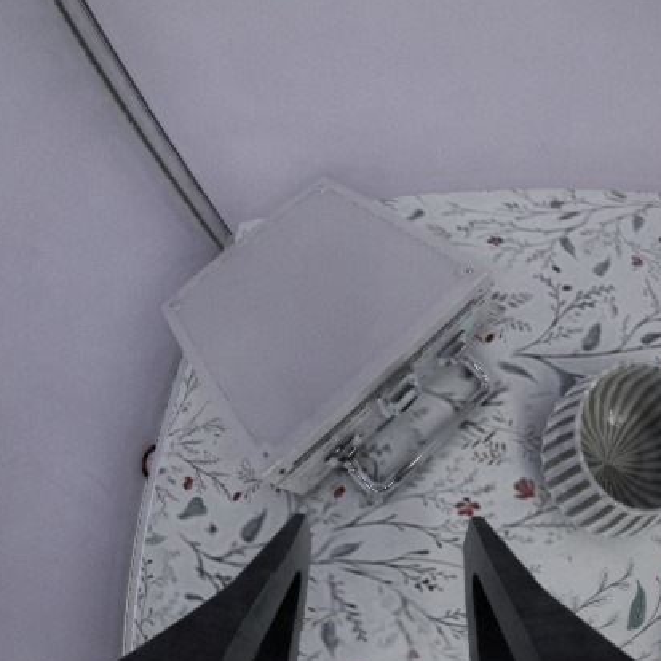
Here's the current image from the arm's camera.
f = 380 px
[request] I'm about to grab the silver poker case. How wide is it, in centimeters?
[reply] About 19.6 centimeters
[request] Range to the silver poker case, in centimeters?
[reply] About 25.4 centimeters
